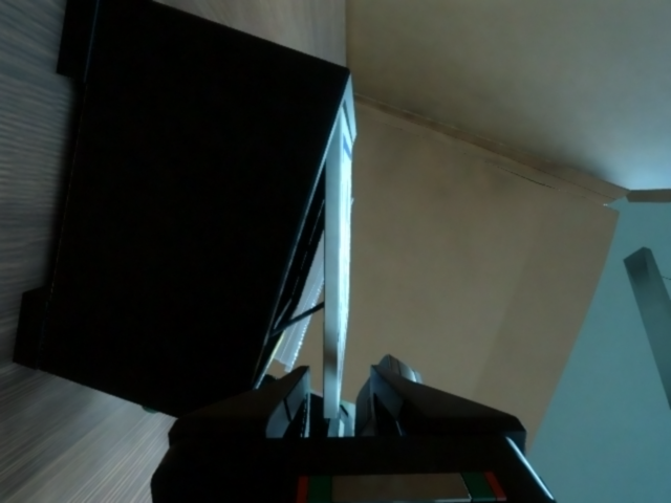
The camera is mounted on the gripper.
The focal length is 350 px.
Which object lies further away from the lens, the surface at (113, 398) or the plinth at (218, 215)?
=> the surface at (113, 398)
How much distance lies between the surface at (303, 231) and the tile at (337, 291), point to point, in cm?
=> 11.7cm
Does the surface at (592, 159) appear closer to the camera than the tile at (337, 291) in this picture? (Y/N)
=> N
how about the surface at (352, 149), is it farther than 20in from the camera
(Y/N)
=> Y
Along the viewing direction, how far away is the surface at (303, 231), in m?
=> 0.240m
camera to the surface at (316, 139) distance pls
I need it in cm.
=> 10.9cm
